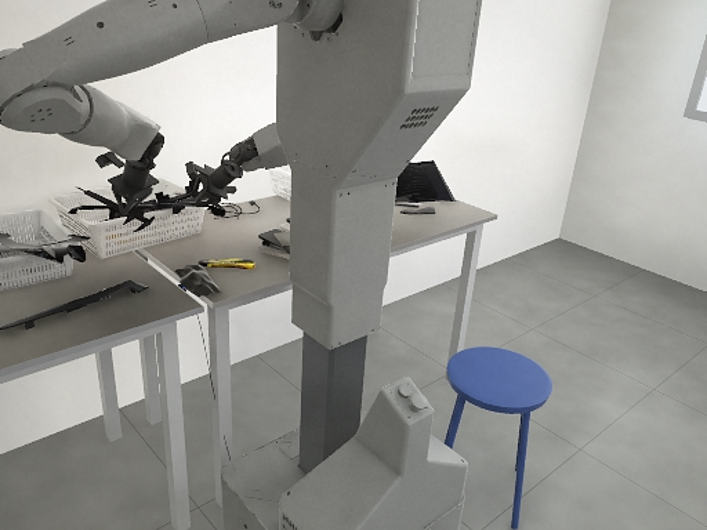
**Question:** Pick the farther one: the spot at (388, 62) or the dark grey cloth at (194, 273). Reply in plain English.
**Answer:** The dark grey cloth at (194, 273).

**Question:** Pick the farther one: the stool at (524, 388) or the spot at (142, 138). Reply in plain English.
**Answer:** The stool at (524, 388).

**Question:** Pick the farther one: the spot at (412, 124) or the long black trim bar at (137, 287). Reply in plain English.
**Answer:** The long black trim bar at (137, 287).

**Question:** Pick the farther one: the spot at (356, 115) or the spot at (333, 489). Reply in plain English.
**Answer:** The spot at (333, 489).

